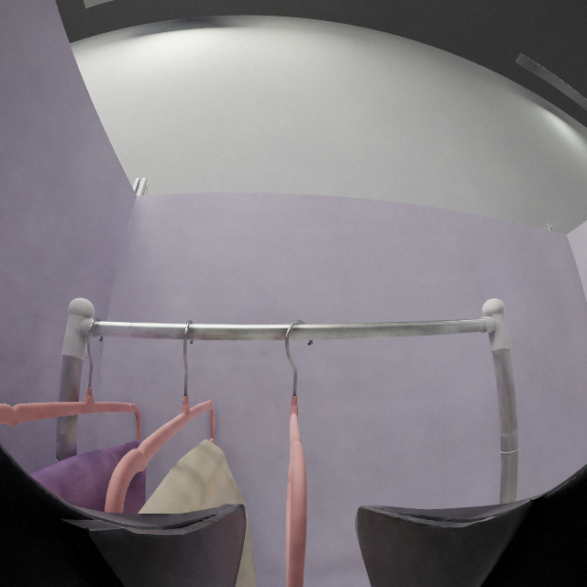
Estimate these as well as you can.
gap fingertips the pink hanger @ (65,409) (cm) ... 22
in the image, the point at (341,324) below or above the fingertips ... above
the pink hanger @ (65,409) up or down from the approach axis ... down
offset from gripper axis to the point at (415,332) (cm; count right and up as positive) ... 12, 0
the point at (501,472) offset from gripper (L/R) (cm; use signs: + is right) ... 25
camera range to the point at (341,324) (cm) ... 29
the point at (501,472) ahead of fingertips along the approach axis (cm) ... 15
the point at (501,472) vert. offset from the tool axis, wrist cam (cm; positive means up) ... -17
